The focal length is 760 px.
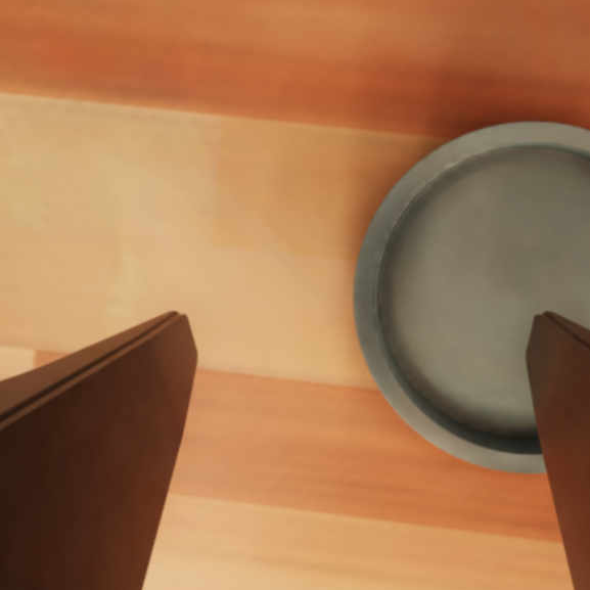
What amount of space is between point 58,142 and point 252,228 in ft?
0.16

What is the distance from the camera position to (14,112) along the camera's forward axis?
17.9 centimetres

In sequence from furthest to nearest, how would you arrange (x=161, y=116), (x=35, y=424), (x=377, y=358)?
1. (x=161, y=116)
2. (x=377, y=358)
3. (x=35, y=424)

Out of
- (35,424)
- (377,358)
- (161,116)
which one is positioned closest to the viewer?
(35,424)

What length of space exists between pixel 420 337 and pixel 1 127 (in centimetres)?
10.8

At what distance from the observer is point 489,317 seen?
145 mm

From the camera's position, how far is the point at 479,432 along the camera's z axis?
0.15m

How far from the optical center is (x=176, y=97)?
0.17m

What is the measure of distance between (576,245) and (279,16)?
8.2 cm

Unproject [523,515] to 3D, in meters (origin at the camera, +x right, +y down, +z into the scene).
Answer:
(0.052, 0.050, 0.175)

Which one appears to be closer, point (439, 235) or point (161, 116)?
point (439, 235)

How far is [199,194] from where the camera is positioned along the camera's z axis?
175 mm

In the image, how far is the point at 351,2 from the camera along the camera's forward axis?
163mm

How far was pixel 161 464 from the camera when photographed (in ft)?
0.36

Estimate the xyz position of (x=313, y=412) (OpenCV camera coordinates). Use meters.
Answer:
(0.005, 0.027, 0.179)

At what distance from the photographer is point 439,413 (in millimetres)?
149

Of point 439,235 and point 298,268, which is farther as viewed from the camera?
point 298,268

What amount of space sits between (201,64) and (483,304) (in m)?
0.08

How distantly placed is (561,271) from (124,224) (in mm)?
98

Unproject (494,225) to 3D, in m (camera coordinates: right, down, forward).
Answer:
(0.038, -0.013, 0.142)

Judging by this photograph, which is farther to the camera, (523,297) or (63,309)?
(63,309)

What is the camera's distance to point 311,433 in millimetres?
180

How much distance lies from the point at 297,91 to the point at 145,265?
2.08 inches
